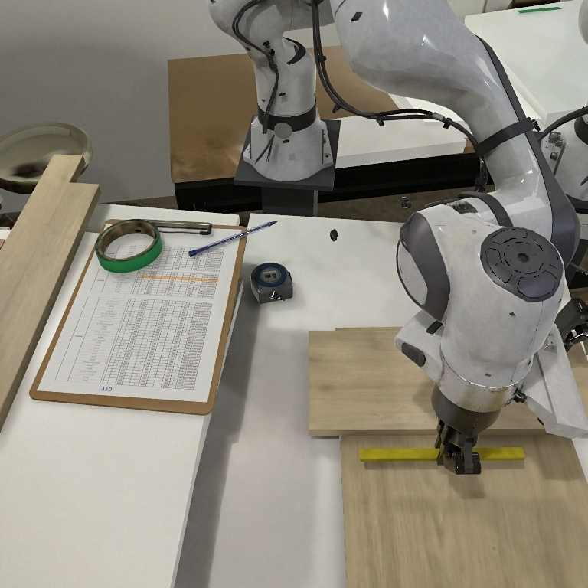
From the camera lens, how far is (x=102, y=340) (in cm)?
78.8

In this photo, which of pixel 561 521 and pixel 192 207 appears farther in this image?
pixel 192 207

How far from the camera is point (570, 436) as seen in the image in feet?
1.985

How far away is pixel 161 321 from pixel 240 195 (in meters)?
0.791

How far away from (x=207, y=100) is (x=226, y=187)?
0.356 metres

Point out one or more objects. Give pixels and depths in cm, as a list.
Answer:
- clipboard (151, 310): 82.0 cm
- green masking tape roll (122, 264): 85.3 cm
- blue pen (195, 251): 88.3 cm
- yellow straightedge bar (426, 455): 76.0 cm

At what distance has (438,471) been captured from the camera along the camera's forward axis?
0.805 meters

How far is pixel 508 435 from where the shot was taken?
83.9 centimetres

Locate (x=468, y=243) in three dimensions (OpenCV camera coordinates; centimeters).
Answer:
(15.0, -4.3, 52.5)

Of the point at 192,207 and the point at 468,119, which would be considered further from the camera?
the point at 192,207

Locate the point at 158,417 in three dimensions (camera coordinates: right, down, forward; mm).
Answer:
(-159, 145, 718)

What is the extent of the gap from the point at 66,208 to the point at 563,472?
806mm

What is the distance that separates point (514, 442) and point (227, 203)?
5.475 feet

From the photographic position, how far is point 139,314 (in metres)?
0.816

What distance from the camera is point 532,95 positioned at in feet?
5.221

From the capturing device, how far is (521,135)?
23.71 inches

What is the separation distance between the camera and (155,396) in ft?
2.400

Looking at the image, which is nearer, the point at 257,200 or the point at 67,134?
the point at 67,134
